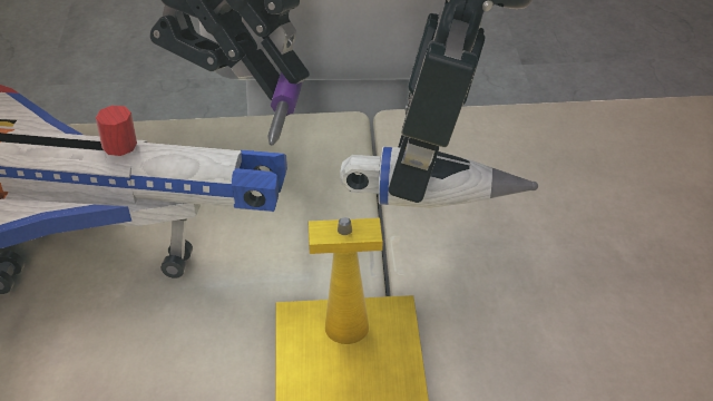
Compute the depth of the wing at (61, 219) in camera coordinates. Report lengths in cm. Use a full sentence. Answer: From the viewpoint of this photo, the wing at (61, 219) is 60.7 cm away.
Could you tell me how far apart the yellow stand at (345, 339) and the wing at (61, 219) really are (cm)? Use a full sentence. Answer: A straight line from the yellow stand at (345, 339) to the wing at (61, 219) would be 19.1 cm long.
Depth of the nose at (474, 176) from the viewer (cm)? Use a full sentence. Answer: Measured from the camera, the nose at (474, 176) is 59.2 cm away.
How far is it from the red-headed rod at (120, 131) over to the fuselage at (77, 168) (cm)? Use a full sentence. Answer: The direct distance between the red-headed rod at (120, 131) and the fuselage at (77, 168) works out to 3.9 cm.
